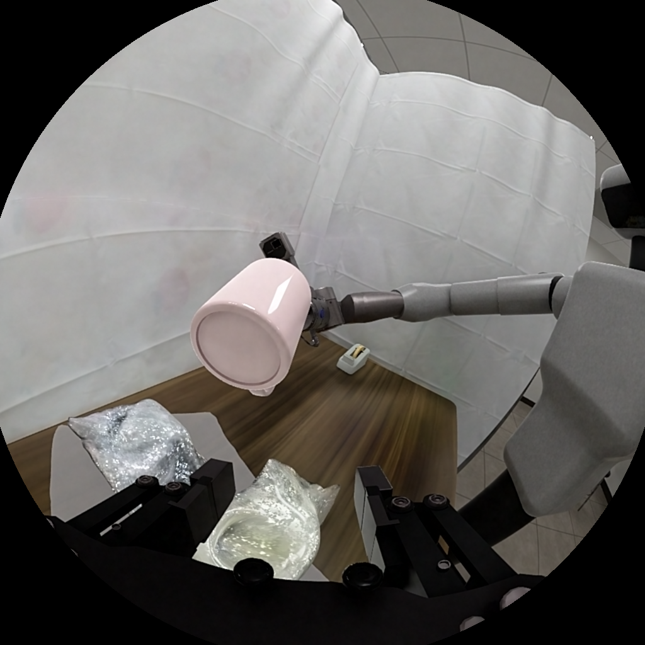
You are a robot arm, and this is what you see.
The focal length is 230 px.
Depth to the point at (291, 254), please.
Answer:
37.3 centimetres
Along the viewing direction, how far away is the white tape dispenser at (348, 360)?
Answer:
64.1 centimetres
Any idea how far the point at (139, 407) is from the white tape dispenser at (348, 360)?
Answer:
52.4 centimetres
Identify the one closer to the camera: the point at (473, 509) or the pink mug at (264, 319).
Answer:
the pink mug at (264, 319)
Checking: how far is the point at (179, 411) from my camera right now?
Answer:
34.1 centimetres
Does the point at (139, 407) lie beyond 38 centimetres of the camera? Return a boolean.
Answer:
false
